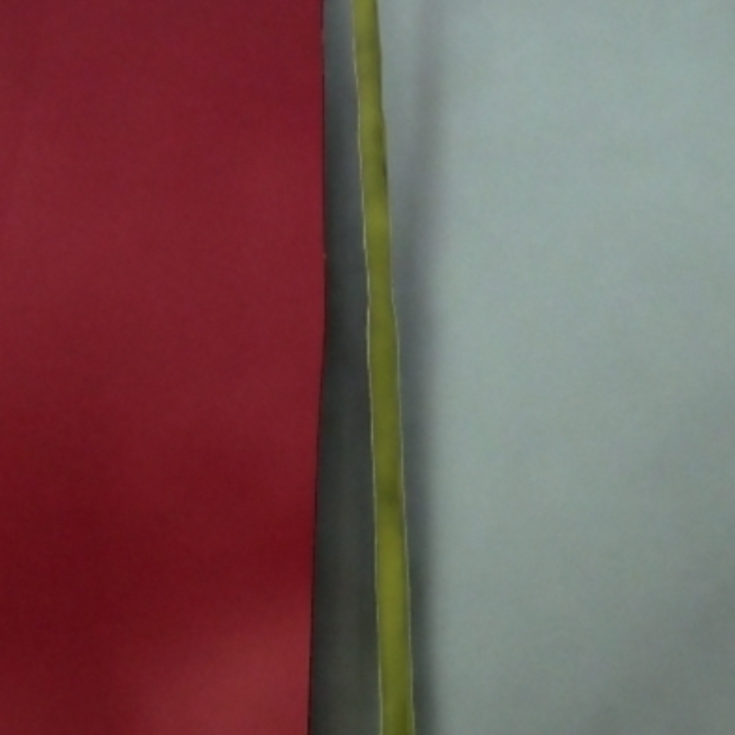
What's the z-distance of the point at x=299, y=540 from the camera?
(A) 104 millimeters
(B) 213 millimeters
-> (A)
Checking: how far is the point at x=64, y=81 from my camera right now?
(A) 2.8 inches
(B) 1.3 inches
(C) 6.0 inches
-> (C)
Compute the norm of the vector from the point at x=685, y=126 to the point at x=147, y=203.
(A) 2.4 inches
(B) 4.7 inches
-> (B)
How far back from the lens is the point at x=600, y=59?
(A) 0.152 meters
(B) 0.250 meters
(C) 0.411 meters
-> (A)
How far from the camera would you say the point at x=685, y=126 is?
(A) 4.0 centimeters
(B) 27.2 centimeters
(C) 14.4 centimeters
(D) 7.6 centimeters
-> (C)
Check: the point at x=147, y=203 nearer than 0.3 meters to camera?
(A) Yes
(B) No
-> (A)
